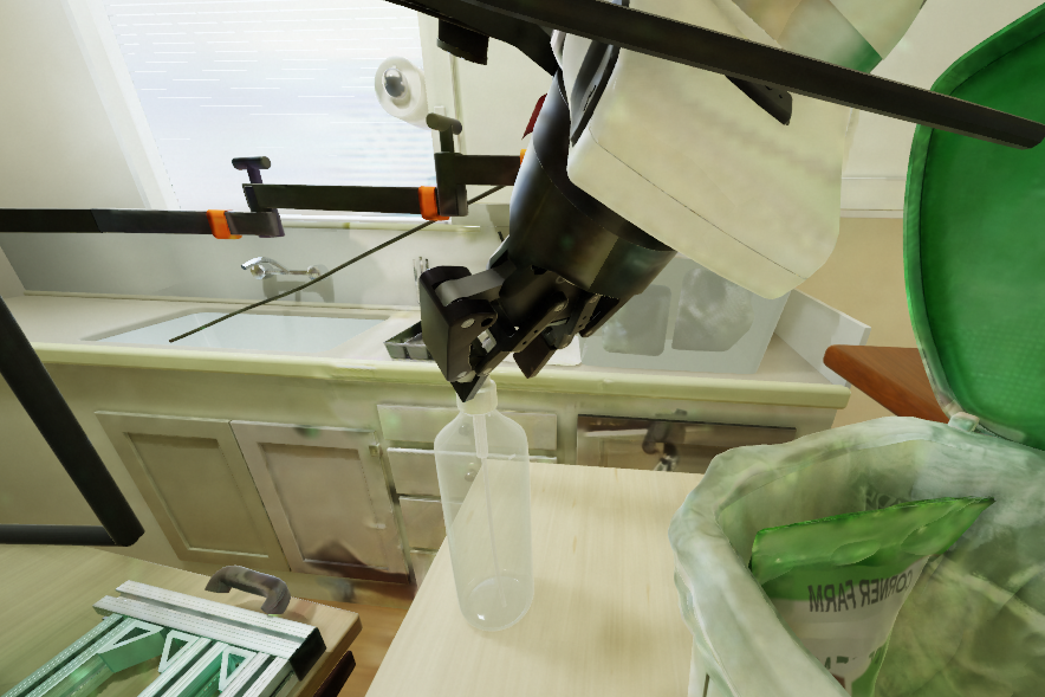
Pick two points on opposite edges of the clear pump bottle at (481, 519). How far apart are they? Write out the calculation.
Actual span ≈ 6.8 cm
Edges: (444, 523), (530, 516)
Span in pixels = sqrt((530 - 444)^2 + (523 - 516)^2) = 86 px
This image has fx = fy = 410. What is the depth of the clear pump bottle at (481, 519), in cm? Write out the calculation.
Depth = focal length * actual span / span in pixels = 410 * 6.8 / 86 = 32.4 cm
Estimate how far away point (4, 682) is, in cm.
44.4
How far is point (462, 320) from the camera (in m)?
0.164
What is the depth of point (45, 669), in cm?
41.9
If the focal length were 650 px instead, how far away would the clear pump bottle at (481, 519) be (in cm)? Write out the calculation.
Depth = focal length * actual span / span in pixels = 650 * 6.8 / 86 = 51.4 cm
